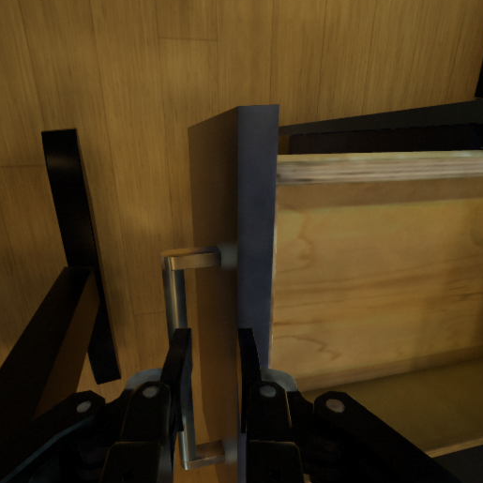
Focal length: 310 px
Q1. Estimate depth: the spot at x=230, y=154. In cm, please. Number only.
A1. 13.8

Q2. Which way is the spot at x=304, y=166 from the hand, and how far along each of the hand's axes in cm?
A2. right: 4.6; up: 7.8; forward: 4.8

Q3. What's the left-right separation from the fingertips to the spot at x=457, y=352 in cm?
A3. right: 29.3

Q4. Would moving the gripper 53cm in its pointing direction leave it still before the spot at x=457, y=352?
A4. no

